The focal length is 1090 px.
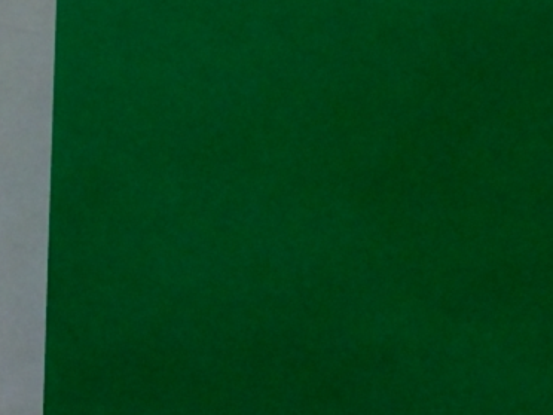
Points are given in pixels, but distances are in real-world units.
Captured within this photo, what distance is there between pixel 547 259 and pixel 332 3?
3.0cm

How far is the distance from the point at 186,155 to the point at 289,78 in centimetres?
1.2

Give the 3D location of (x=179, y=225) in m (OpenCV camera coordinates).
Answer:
(-0.009, 0.002, 0.100)

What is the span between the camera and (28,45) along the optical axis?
25.4cm

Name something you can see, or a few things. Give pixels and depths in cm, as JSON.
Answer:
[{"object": "green cube", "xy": [266, 142], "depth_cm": 10.0}]

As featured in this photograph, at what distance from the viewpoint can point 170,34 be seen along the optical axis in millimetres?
101

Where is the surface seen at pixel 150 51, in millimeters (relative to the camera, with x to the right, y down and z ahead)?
(-12, -14, 101)

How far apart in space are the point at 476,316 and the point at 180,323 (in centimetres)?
2.7

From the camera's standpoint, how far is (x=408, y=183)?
0.099 meters

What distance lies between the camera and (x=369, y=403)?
0.323ft

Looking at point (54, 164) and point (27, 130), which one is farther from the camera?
point (27, 130)

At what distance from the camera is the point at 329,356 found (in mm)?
99

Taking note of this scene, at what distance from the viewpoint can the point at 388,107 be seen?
0.327 ft

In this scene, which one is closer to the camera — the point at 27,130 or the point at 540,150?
the point at 540,150

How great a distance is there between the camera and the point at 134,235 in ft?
0.329

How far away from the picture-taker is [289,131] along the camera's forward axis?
10.0 cm
